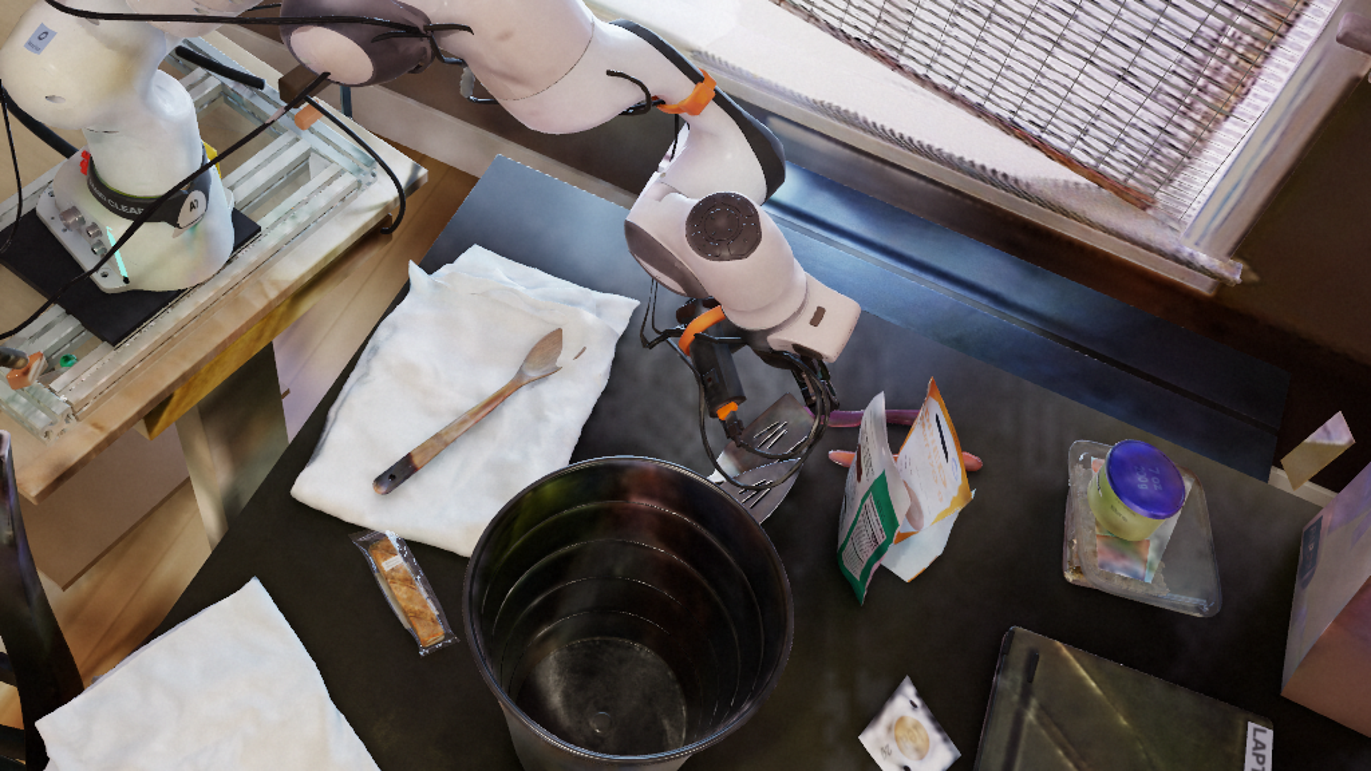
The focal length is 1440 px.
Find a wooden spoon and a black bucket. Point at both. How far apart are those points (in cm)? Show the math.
Wooden spoon: pixel (540, 368), depth ≈ 161.0 cm
Black bucket: pixel (651, 652), depth ≈ 146.1 cm
Offset across the image ≈ 31.7 cm
Depth offset = 161.0 − 146.1 = 14.9 cm
Total distance = √(offset across the image² + depth offset²) = √(31.7² + 14.9²) = 35.0 cm
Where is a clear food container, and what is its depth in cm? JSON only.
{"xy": [1174, 572], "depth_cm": 153.5}
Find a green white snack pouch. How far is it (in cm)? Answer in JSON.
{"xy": [865, 494], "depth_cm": 144.4}
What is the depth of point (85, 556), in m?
2.125
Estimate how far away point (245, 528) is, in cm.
147.6
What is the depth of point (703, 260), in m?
1.299
